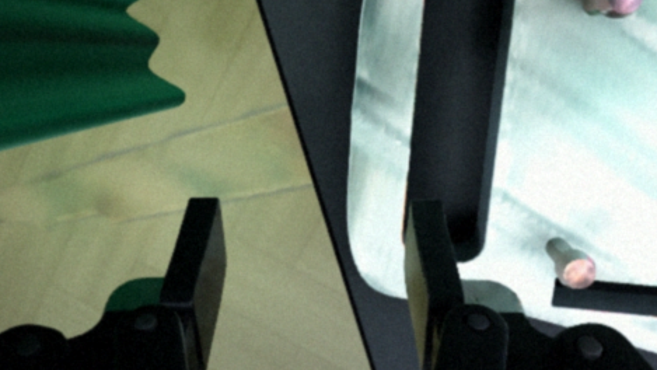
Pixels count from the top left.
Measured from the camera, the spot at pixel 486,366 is 10.2 cm away.
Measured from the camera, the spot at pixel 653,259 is 20.3 cm away.
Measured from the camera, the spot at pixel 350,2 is 21.6 cm away.
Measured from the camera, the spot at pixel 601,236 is 20.3 cm away.
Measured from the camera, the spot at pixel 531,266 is 20.8 cm away.
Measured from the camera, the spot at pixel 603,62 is 19.2 cm away.
